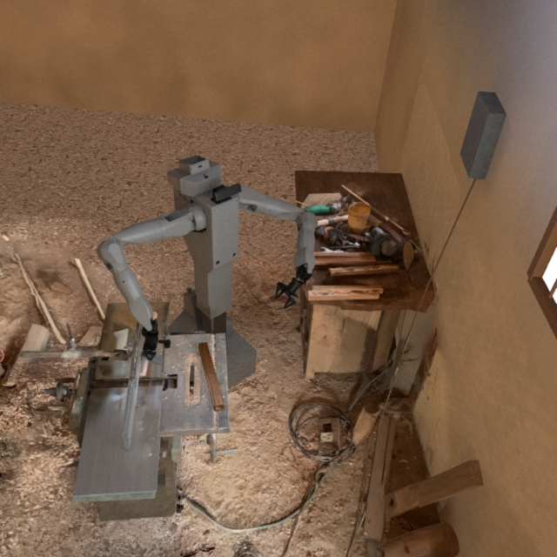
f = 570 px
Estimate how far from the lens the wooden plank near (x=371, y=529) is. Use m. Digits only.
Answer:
3.33
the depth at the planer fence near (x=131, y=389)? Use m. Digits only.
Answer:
2.79
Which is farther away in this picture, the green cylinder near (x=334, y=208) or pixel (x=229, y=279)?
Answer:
green cylinder near (x=334, y=208)
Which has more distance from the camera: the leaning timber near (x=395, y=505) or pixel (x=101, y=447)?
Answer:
leaning timber near (x=395, y=505)
